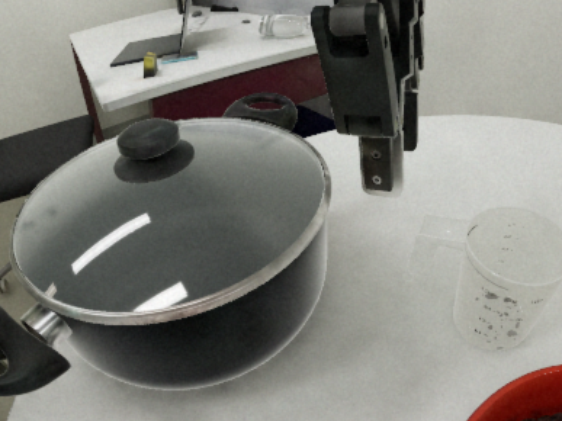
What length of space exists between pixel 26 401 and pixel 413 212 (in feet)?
1.347

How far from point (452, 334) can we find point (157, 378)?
21.7 centimetres

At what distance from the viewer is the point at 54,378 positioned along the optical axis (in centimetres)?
17.3

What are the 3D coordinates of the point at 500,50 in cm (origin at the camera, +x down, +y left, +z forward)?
(-35.8, -51.4, 77.0)

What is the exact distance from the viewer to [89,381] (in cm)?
27.4

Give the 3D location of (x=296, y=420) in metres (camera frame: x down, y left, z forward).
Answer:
(0.144, -0.010, 0.247)

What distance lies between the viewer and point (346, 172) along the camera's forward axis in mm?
489

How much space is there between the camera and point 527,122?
0.553 metres

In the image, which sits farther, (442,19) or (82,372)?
(442,19)

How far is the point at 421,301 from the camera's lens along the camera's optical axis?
12.46 inches

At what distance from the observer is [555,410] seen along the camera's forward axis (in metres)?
0.191

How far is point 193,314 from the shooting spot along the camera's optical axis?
0.194 m

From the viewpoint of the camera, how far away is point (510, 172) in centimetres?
44.9

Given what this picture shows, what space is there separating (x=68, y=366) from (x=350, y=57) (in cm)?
20.4

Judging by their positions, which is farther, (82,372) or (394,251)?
(394,251)

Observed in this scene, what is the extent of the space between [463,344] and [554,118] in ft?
2.353

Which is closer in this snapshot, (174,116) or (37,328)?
(37,328)
